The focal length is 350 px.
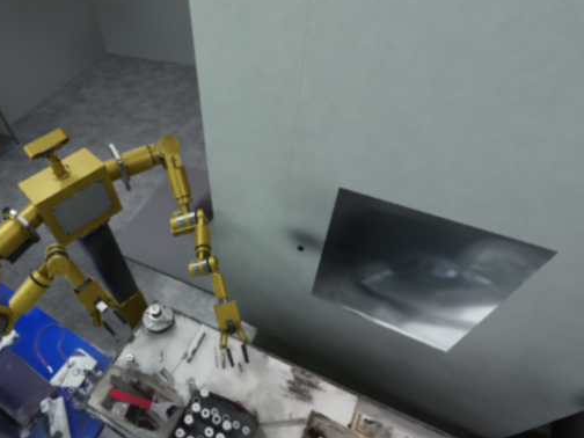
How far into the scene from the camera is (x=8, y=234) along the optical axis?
1075mm

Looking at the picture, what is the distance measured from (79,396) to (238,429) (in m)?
0.797

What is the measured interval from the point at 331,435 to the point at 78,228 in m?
1.202

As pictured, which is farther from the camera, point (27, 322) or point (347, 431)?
point (27, 322)

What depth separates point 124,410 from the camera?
1103 mm

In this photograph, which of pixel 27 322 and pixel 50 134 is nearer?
pixel 50 134

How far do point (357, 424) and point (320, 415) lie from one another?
0.140 meters

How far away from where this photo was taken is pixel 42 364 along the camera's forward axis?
4.854 ft

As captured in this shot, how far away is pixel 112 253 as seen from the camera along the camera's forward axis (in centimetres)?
154.5

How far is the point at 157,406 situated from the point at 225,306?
435 mm

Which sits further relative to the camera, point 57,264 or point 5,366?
point 5,366

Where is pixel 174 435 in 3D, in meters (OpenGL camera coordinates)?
(-0.382, -0.734, -1.087)

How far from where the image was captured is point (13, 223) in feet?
3.603

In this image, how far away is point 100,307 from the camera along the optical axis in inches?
41.65

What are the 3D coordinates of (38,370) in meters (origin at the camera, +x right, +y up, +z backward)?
(-1.233, -0.750, -1.458)

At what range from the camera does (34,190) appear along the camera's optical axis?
3.776ft

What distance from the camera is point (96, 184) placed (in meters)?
1.279
